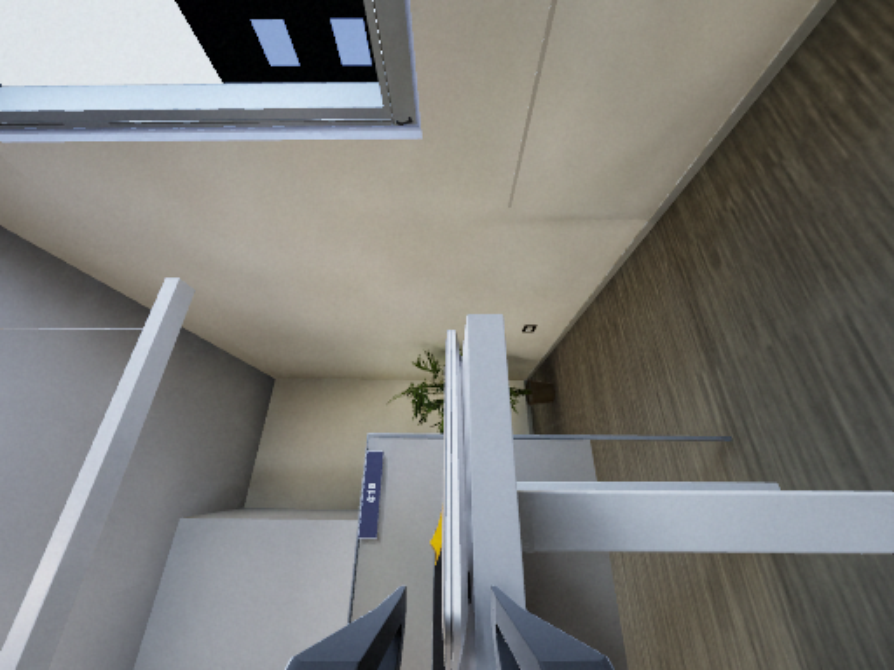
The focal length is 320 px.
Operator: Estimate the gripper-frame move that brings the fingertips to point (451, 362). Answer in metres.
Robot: right by 0.003, up by 0.111, forward by 0.108
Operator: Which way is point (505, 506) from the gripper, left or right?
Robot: right
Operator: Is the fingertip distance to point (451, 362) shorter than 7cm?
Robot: no
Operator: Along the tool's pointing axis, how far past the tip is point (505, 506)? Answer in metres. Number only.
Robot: 0.019
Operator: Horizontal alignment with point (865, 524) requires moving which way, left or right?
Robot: right
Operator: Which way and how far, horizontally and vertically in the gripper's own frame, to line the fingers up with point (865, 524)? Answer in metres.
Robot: right by 0.393, down by 0.041
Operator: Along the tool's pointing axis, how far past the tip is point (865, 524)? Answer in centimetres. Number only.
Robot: 15.6
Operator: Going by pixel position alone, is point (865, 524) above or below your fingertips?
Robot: above
